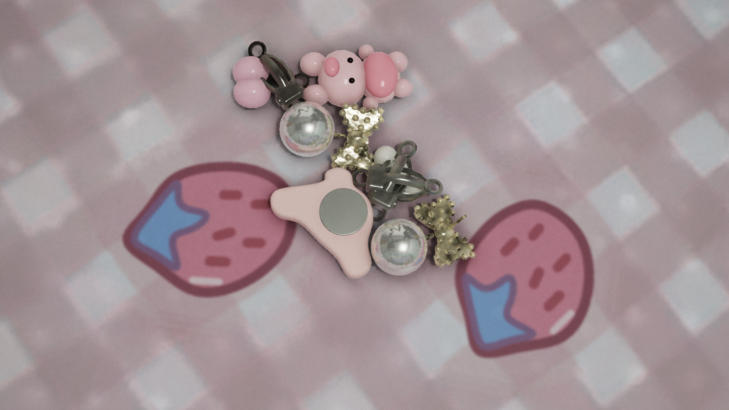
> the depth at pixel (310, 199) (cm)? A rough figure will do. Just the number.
20
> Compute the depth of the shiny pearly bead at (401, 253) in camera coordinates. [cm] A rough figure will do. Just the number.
19
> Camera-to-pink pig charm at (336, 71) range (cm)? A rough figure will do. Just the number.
20
